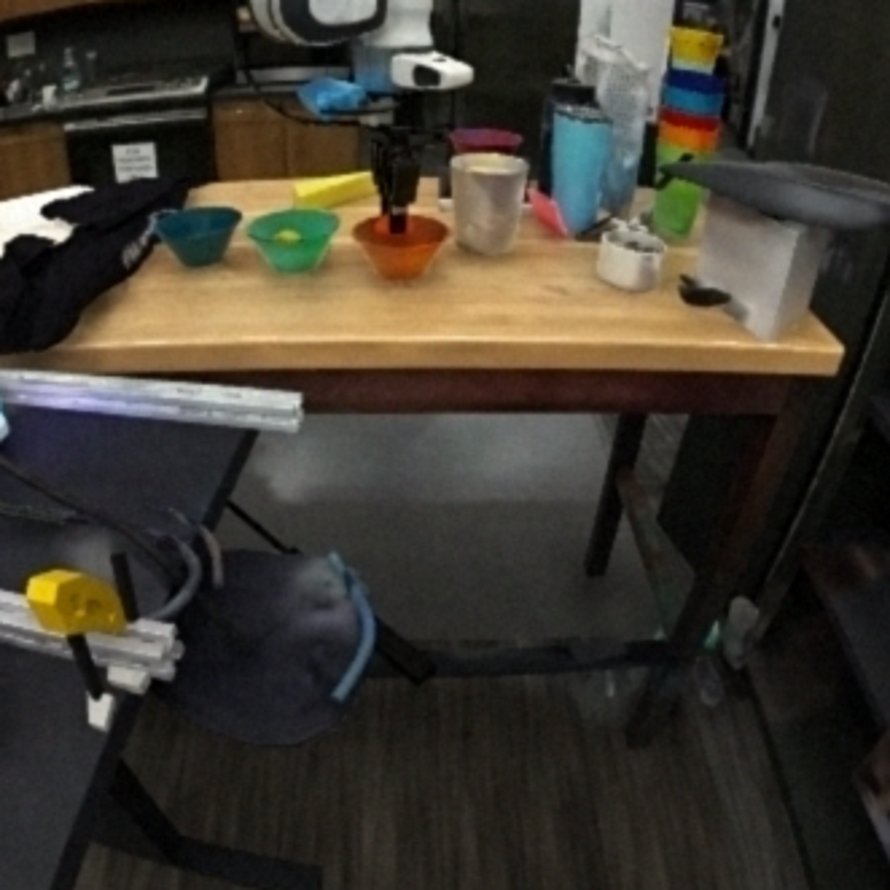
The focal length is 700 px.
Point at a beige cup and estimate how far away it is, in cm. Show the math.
Pixel: (474, 213)
Edge pixels: (451, 204), (520, 204)
Span in the image = 520 − 451 = 69 px
True span ≈ 9.0 cm
Distance from the camera = focal length × true span ÷ span in the image = 700 × 9.0 ÷ 69 = 91.3 cm
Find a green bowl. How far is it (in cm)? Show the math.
Pixel: (299, 254)
Edge pixels: (252, 241), (330, 241)
Span in the image = 330 − 252 = 78 px
True span ≈ 9.6 cm
Distance from the camera = focal length × true span ÷ span in the image = 700 × 9.6 ÷ 78 = 86.2 cm
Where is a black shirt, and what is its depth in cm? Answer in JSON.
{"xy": [17, 310], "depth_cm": 73.0}
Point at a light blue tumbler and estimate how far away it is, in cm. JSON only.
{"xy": [587, 141], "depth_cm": 90.6}
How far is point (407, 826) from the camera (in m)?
1.248
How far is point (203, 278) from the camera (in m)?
0.847
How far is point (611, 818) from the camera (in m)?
1.265
